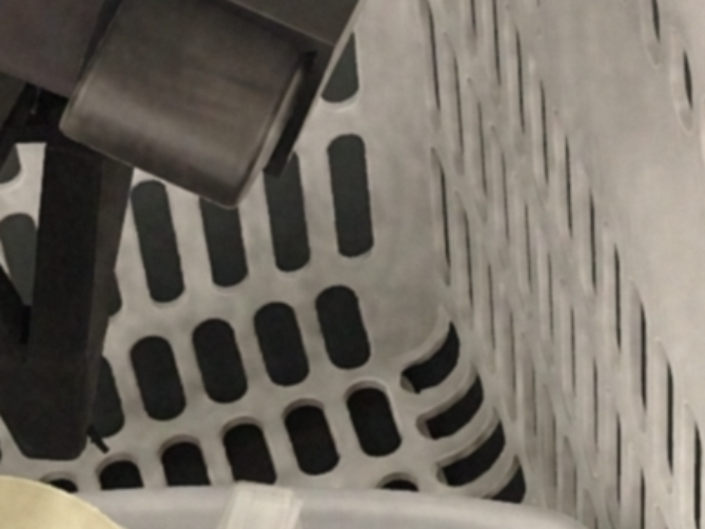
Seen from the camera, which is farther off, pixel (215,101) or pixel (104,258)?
Pixel (104,258)
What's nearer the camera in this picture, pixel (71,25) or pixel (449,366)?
Pixel (71,25)
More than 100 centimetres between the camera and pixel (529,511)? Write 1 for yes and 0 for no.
0
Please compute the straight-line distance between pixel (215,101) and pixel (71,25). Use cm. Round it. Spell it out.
Three centimetres
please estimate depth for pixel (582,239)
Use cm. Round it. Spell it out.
Sixty-nine centimetres
